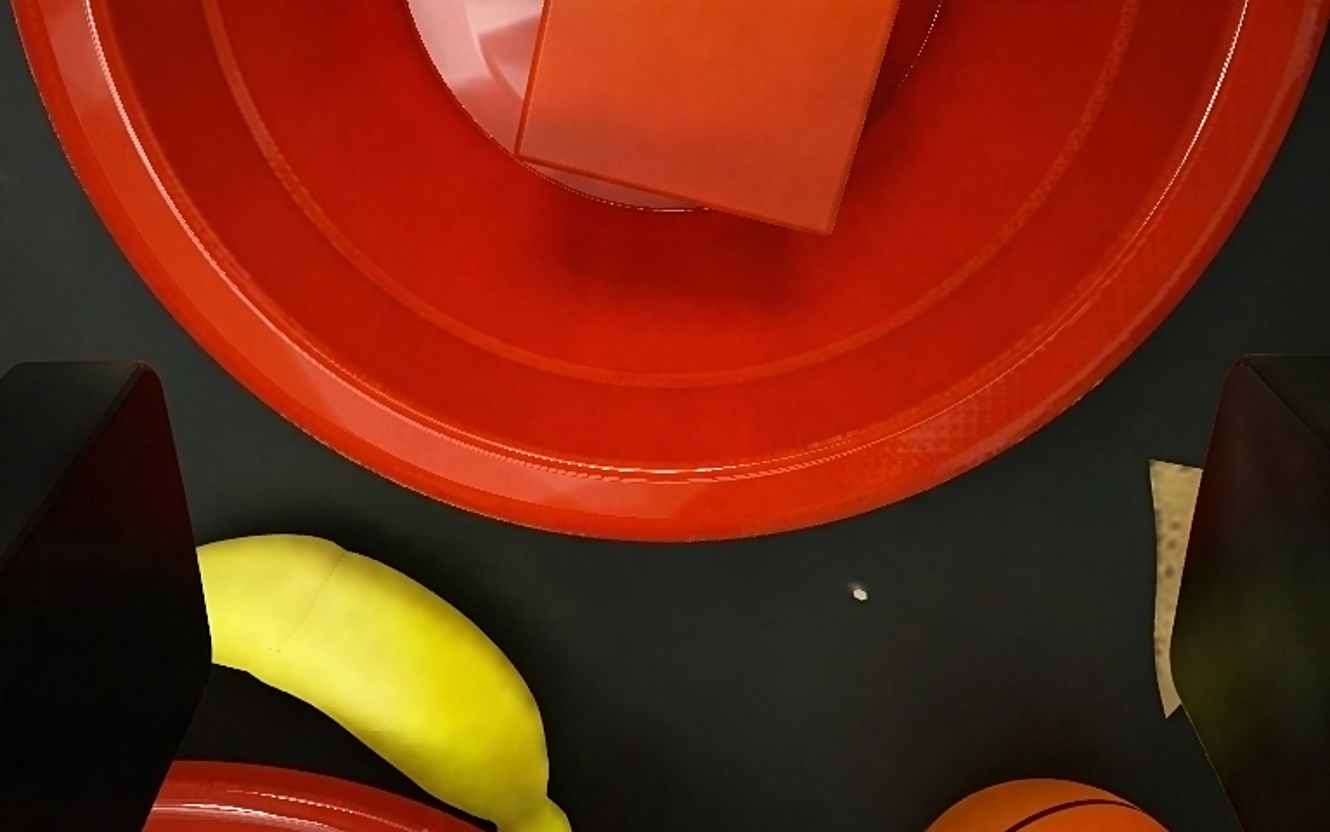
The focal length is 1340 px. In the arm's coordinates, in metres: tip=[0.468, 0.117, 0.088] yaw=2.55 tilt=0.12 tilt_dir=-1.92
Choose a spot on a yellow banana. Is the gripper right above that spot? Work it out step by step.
Yellow banana: pixel (404, 671)
Spot straight below the gripper: (700, 161)
Offset right in the image ≈ -0.053 m
Offset up in the image ≈ -0.096 m
Image right, in the arm's axes = (cos(yaw), sin(yaw)) = (cos(2.55), sin(2.55)) = (-0.830, 0.558)
Image up, in the arm's axes = (-sin(yaw), cos(yaw)) = (-0.558, -0.830)
Move = offset right × image right + offset up × image up = -0.053 × (-0.830, 0.558) + (-0.096) × (-0.558, -0.830) = (0.098, 0.050) m
Goal = tip + move = (0.468, 0.117) + (0.098, 0.050) = (0.566, 0.167) m
Distance to move = √(0.098² + 0.050²) = 0.110 m
Lined up (within 0.02 m)? 0.110 ≥ 0.02, so no
